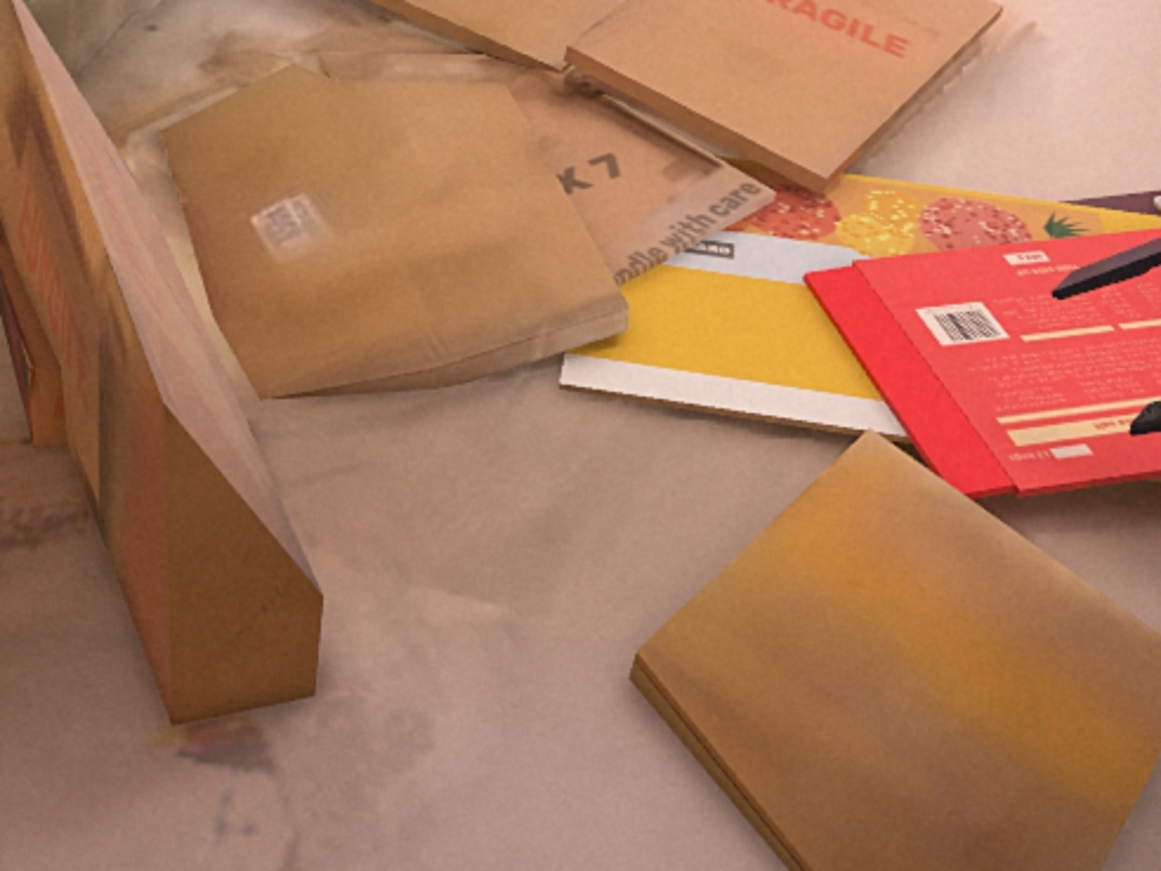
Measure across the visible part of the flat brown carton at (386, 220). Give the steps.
Actual size ≈ 25.3 cm
Endpoints: (203, 280), (552, 166)
Size in pixels = √((552 - 203)² + (280 - 166)²) = 367 px
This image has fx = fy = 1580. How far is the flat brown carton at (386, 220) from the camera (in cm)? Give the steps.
Distance = focal length · actual size / size in pixels = 1580 · 25.3 / 367 = 108.9 cm
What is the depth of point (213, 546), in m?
0.681
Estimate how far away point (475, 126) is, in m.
1.128
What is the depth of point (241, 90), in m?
1.171
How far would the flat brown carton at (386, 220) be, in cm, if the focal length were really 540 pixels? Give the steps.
Distance = focal length · actual size / size in pixels = 540 · 25.3 / 367 = 37.2 cm
